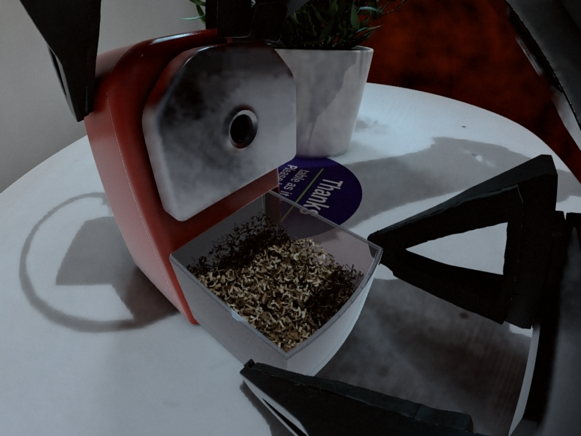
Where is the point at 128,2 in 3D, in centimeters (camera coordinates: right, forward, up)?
(-30.9, 39.9, 41.1)

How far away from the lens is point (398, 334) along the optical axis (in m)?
0.12

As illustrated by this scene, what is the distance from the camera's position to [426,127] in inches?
13.37

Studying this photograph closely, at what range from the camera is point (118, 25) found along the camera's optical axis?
1.320 feet

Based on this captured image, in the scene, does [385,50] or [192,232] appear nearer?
[192,232]

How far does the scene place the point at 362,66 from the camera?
0.21 meters

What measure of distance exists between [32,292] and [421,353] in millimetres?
221

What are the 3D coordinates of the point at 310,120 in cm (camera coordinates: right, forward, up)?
(1.6, 23.0, 7.9)

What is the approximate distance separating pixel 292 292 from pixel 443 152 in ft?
0.81

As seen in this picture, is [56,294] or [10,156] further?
[10,156]

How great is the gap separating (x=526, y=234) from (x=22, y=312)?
0.818 feet

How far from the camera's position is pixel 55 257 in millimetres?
158

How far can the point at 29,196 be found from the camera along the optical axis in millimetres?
226

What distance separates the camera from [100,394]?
0.09 metres

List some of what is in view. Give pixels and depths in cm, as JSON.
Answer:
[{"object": "red pencil sharpener", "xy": [198, 122], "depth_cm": 7.3}]

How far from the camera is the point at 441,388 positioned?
0.318 feet

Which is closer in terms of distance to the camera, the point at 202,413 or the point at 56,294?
the point at 202,413

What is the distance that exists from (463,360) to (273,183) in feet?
0.39
